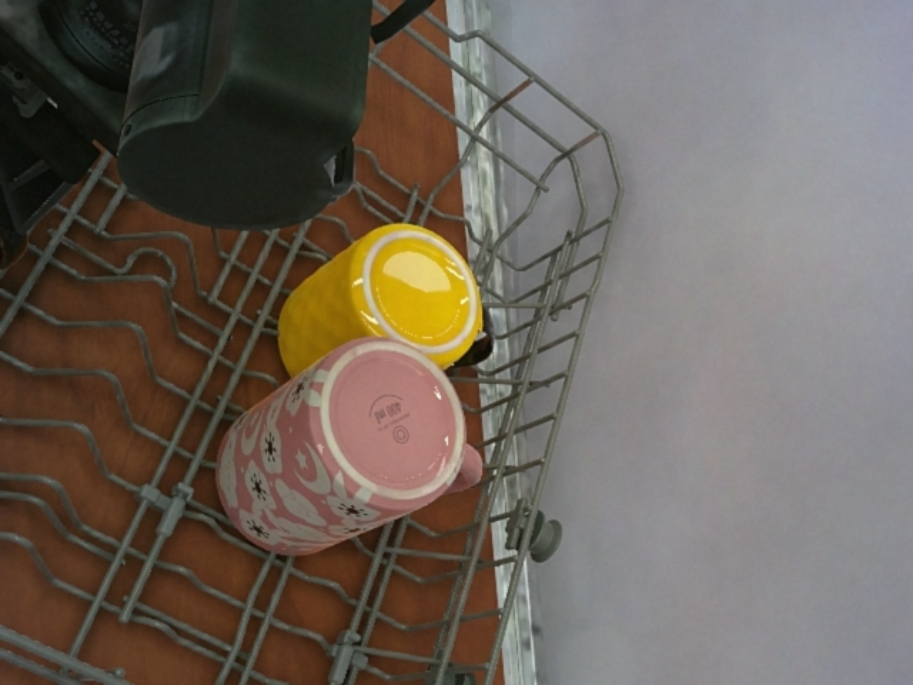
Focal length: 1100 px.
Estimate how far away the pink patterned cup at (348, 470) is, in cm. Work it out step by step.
Physical size ≈ 8.1 cm
Edge pixels: (305, 368), (373, 527)
Size in pixels = √((373 - 305)² + (527 - 368)²) = 173 px
Distance from the camera = focal length · physical size / size in pixels = 1100 · 8.1 / 173 = 51.5 cm
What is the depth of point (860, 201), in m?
0.565
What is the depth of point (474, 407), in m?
0.704
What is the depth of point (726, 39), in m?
0.663
